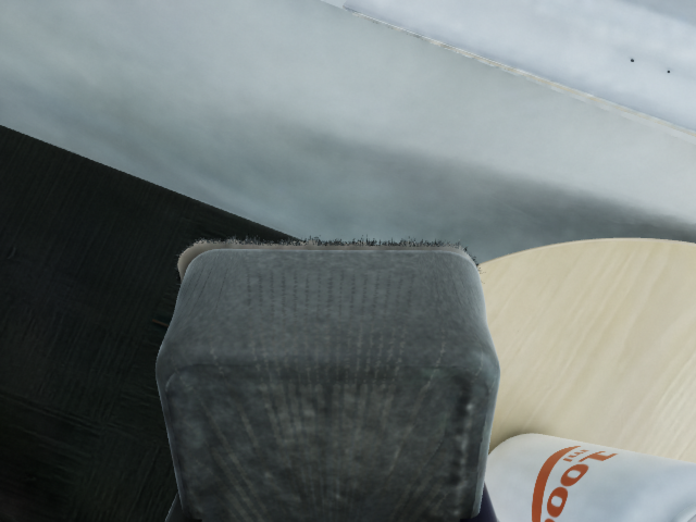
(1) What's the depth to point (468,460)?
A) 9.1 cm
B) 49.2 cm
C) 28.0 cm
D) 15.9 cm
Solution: A
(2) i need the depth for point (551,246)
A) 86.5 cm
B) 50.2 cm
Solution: B
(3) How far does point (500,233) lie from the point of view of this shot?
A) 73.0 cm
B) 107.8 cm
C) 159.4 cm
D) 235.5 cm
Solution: A
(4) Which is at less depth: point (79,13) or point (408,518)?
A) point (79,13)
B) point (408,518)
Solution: B
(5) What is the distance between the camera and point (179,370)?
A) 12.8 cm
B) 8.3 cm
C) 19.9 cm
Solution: B
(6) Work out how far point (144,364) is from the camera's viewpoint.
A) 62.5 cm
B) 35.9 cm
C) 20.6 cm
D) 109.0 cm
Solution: D
